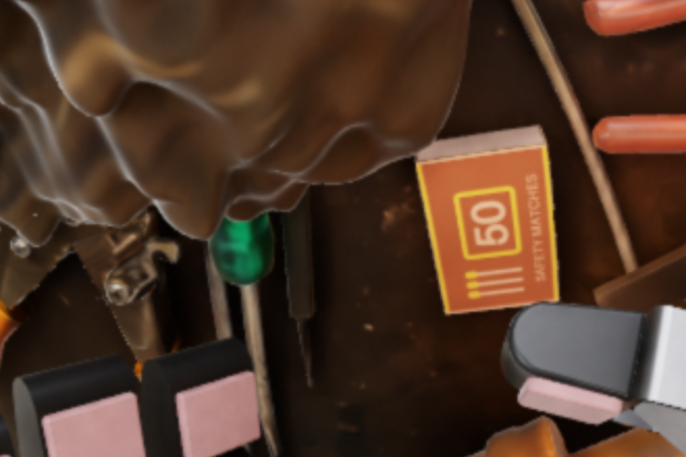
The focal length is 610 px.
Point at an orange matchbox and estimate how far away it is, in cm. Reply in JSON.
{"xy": [512, 248], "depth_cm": 18.9}
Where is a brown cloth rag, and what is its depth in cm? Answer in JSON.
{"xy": [242, 42], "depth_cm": 11.4}
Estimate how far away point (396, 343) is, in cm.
23.9
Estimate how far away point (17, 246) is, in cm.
21.5
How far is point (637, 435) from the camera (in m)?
0.218
